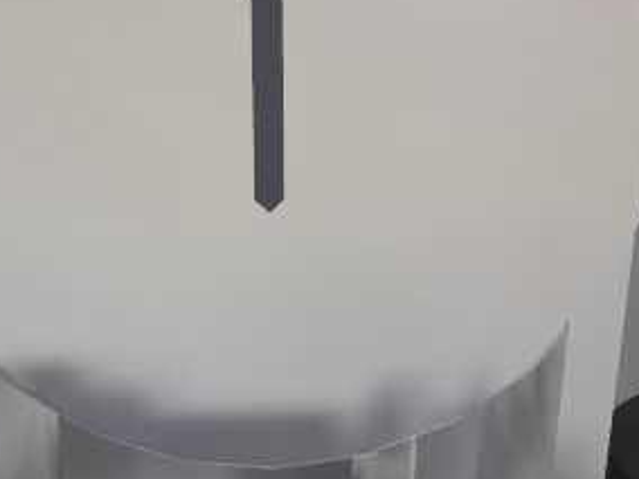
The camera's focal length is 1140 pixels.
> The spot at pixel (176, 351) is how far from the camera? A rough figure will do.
4 in.
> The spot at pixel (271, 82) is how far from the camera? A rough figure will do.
3 in.
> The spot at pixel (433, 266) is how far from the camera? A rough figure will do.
4 in.
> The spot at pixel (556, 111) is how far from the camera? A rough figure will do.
3 in.
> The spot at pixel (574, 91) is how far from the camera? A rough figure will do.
3 in.
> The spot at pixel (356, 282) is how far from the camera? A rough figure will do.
4 in.
